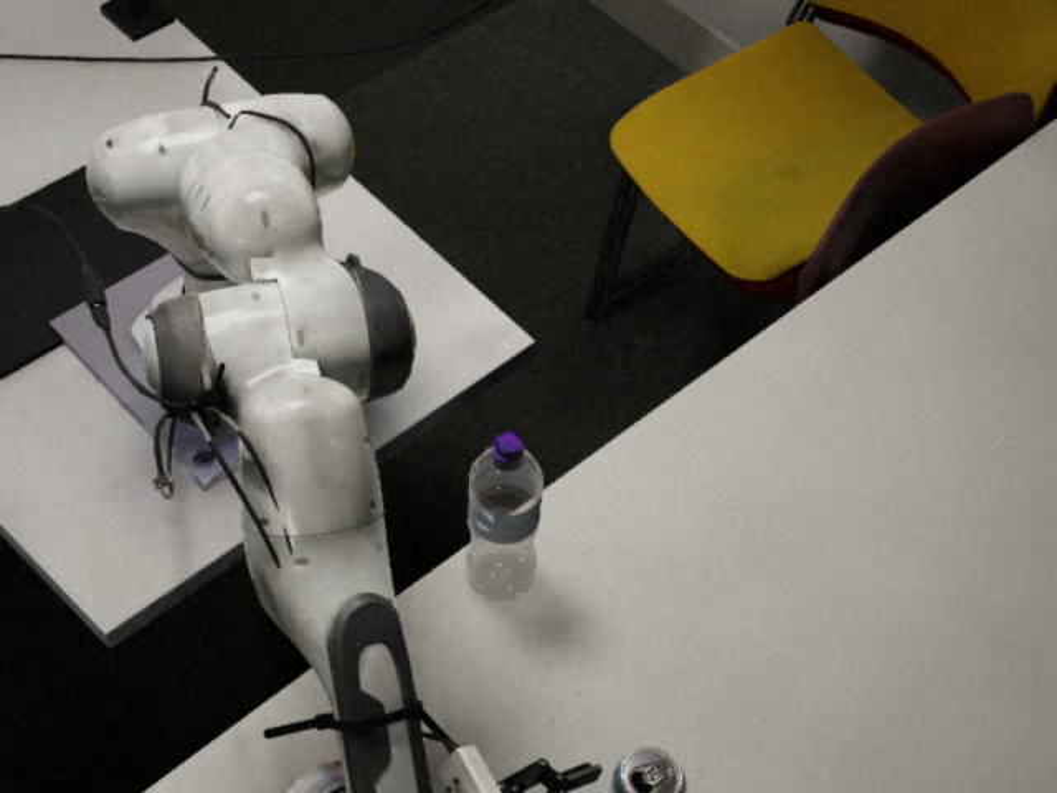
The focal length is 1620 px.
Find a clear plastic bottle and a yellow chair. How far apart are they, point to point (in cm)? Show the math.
Clear plastic bottle: at (494, 567), depth ≈ 165.2 cm
Yellow chair: at (805, 131), depth ≈ 255.0 cm
Difference across the image ≈ 75.7 cm
Depth difference = 255.0 − 165.2 = 89.8 cm
Distance = √(difference across the image² + depth difference²) = √(75.7² + 89.8²) = 117.5 cm
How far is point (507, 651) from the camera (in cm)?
167.1
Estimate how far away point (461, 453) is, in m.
2.724
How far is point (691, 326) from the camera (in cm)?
291.9
